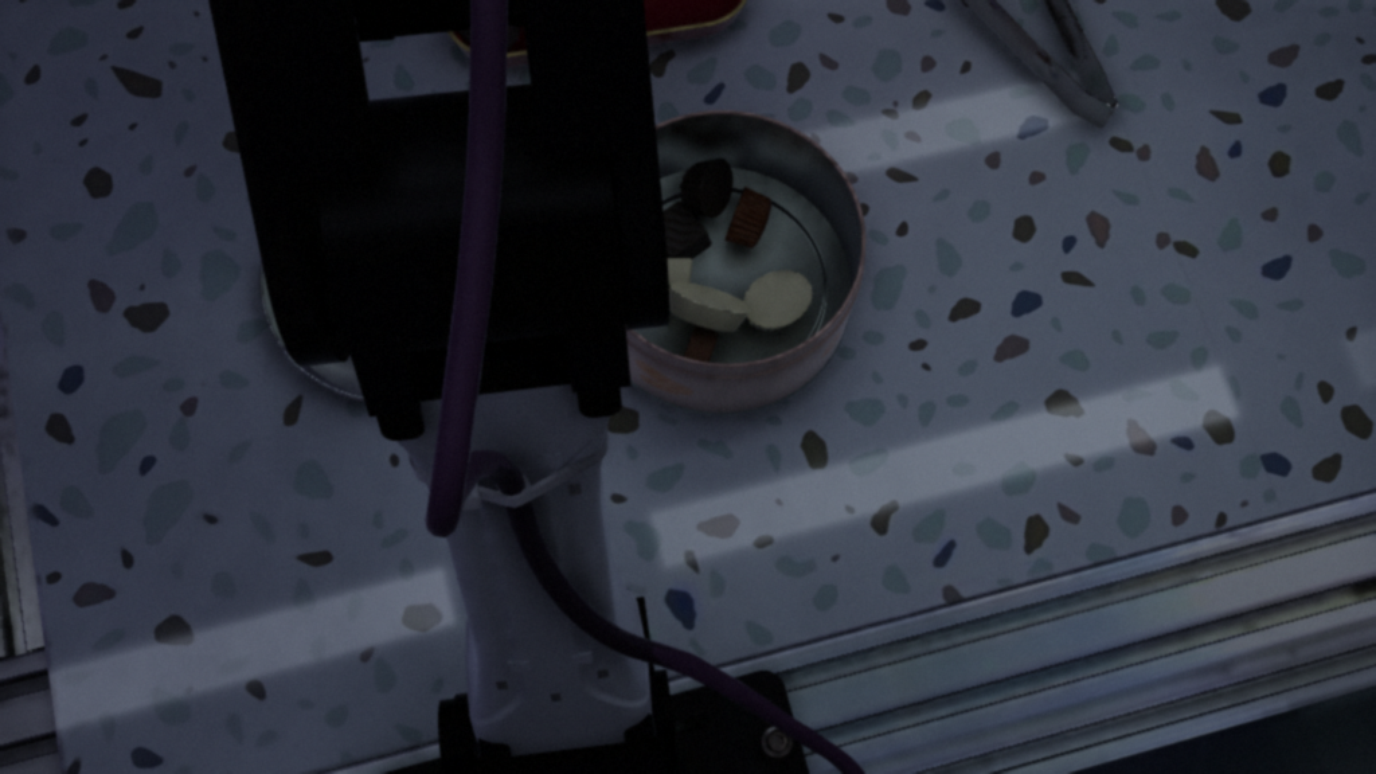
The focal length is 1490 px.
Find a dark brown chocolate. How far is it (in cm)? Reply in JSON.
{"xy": [708, 195], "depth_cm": 75.0}
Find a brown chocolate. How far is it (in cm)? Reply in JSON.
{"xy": [749, 234], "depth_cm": 74.6}
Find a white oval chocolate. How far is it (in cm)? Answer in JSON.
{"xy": [688, 301], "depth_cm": 71.1}
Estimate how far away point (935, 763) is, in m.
0.684
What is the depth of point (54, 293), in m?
0.752
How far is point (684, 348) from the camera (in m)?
0.744
